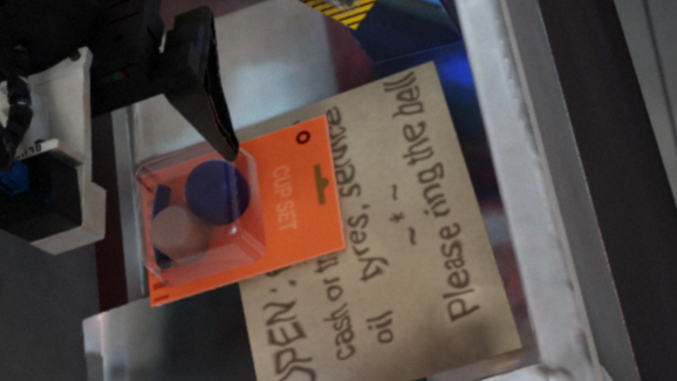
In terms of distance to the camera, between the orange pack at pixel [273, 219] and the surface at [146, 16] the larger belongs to the orange pack at pixel [273, 219].
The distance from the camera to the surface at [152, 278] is 82 cm.
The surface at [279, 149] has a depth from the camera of 83 cm.
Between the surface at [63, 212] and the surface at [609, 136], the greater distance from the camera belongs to the surface at [609, 136].
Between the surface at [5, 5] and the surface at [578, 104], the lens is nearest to the surface at [5, 5].
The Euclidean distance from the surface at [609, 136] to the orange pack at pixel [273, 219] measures 53 cm.
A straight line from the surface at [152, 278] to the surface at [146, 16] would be 18 cm long.
